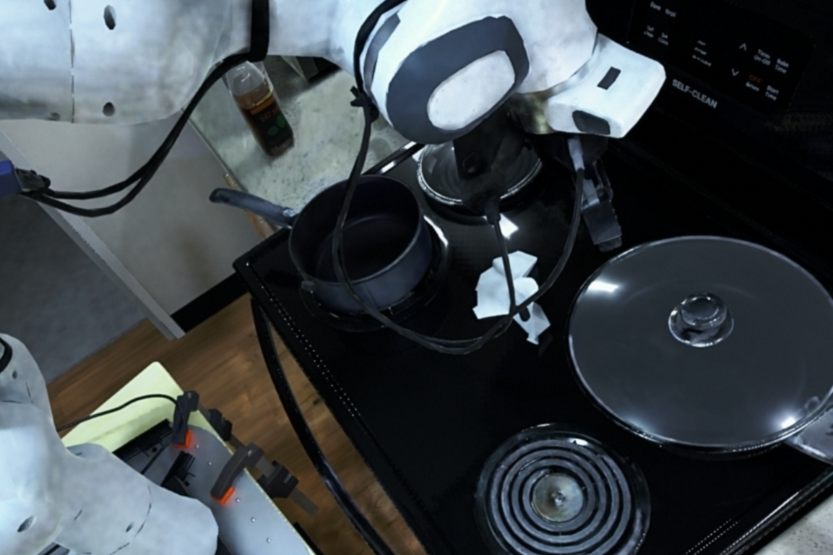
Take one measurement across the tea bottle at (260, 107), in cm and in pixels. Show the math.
Actual size ≈ 6.7 cm
Opposite edges: (243, 117), (276, 100)
Size in pixels = √((276 − 243)² + (117 − 100)²) = 37 px
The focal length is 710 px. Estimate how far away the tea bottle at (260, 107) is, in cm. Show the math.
Depth = focal length × actual size ÷ size in pixels = 710 × 6.7 ÷ 37 = 128.6 cm
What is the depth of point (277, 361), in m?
1.083
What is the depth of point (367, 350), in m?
0.974
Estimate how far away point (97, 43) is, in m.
0.410
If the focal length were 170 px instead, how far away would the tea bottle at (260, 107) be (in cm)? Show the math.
Depth = focal length × actual size ÷ size in pixels = 170 × 6.7 ÷ 37 = 30.8 cm
